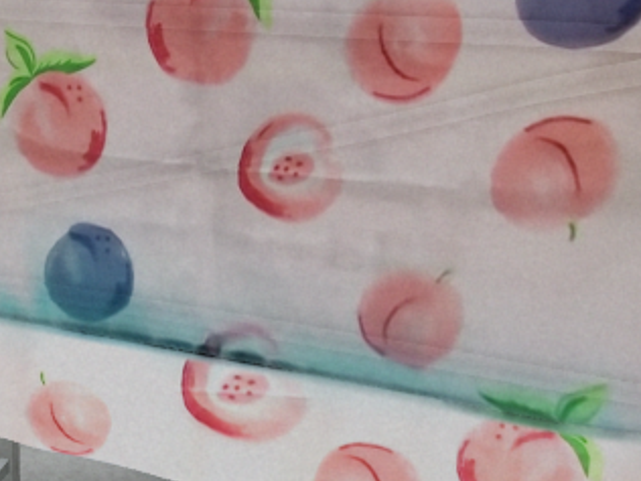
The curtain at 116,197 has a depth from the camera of 36.6 in.
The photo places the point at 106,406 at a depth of 38.7 in.
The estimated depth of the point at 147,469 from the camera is 39.2 in.
